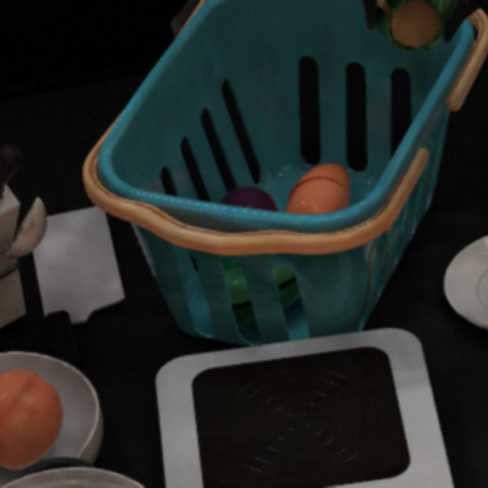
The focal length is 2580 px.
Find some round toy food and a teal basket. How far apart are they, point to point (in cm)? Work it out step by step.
Round toy food: at (16, 419), depth ~ 142.3 cm
Teal basket: at (166, 232), depth ~ 142.0 cm
Difference in the image plane ~ 13.2 cm
Depth difference = 142.3 - 142.0 = 0.3 cm
Straight-line distance = sqrt(difference in the image plane**2 + depth difference**2) = sqrt(13.2**2 + 0.3**2) = 13.2 cm
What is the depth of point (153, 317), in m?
1.564
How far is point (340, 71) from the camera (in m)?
1.620
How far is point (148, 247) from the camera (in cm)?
148.9
